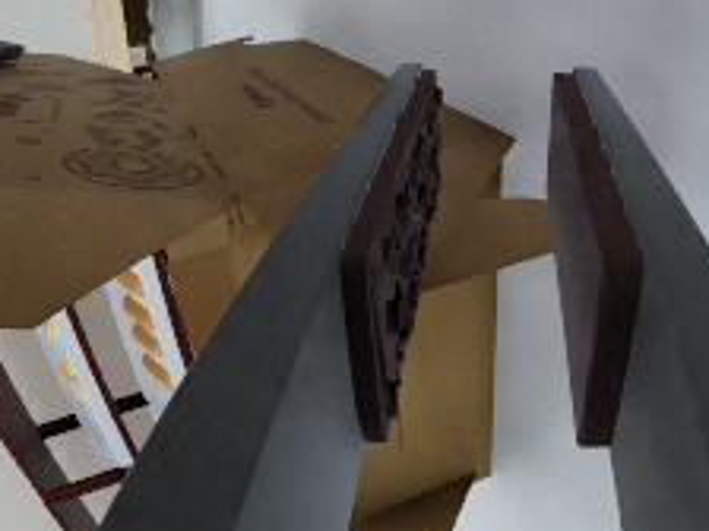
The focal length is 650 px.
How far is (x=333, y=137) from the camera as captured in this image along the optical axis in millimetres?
170

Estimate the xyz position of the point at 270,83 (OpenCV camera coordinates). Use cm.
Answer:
(-3.2, -6.5, 22.9)

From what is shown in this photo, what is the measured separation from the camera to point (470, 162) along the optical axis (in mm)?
148

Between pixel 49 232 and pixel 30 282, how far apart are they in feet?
0.07

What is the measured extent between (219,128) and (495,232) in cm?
10.3

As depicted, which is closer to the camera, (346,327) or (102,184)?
(346,327)

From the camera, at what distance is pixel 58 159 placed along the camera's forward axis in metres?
0.14

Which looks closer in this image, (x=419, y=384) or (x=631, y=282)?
(x=631, y=282)

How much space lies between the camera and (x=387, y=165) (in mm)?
61

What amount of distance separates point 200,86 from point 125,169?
0.10m

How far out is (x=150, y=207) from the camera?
0.418 feet

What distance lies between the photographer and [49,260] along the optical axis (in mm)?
95

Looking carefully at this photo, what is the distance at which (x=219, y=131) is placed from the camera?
7.29 inches

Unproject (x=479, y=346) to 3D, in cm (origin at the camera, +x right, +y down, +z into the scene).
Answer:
(3.8, 2.5, 19.5)

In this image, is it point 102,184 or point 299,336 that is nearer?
point 299,336

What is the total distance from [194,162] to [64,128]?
43mm

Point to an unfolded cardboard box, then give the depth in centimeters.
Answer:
(64,194), 12.4 centimeters

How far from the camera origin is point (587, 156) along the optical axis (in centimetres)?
6.0
